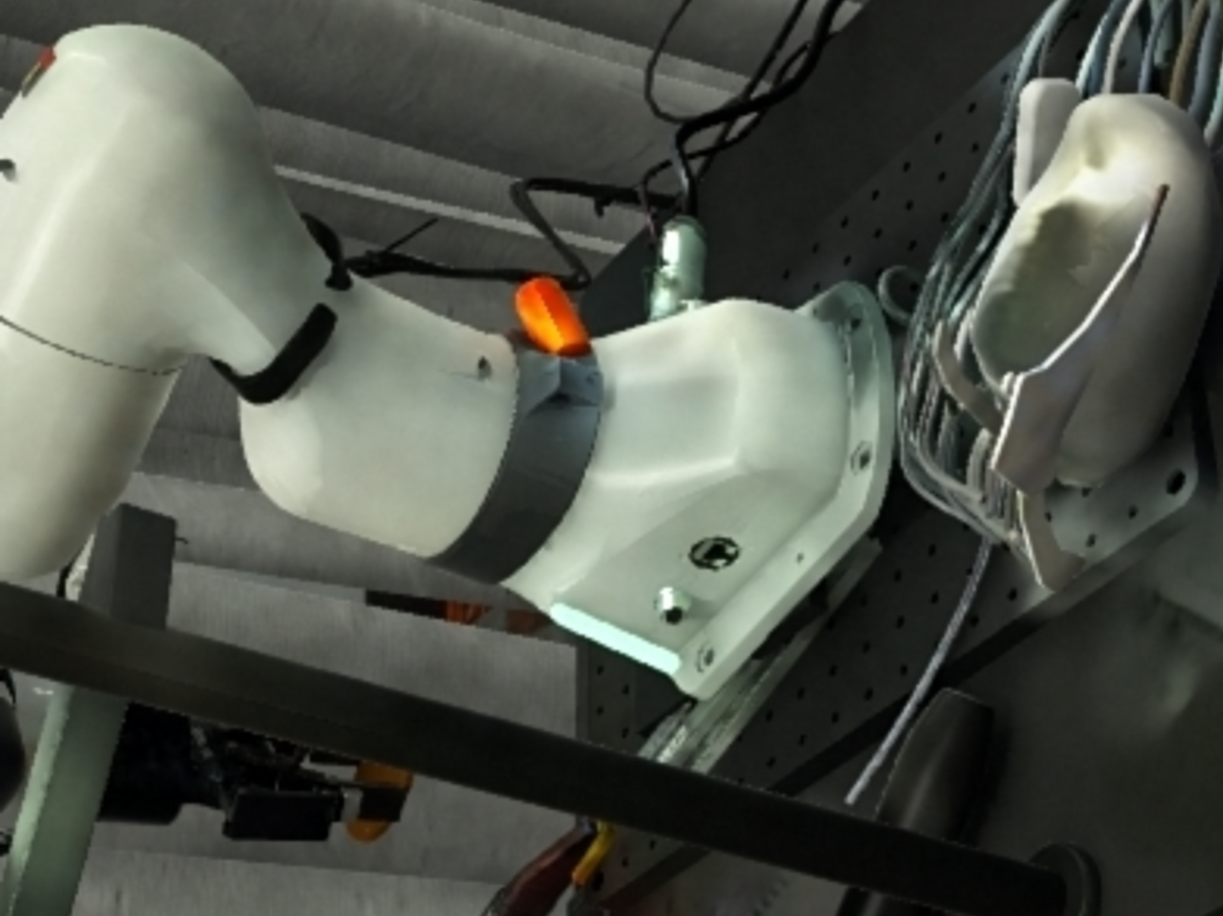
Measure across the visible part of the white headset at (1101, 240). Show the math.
True size ≈ 16.8 cm
Opposite edges: (1013, 485), (1154, 94)
Size in pixels = √((1154 − 1013)² + (485 − 94)²) = 416 px
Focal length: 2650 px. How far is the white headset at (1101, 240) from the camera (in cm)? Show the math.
Distance = focal length × true size / size in pixels = 2650 × 16.8 / 416 = 107.0 cm
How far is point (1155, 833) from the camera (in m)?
1.039
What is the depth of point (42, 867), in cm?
90.2
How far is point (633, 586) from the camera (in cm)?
123.9
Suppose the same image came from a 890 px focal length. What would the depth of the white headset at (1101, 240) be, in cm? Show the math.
Distance = focal length × true size / size in pixels = 890 × 16.8 / 416 = 35.9 cm
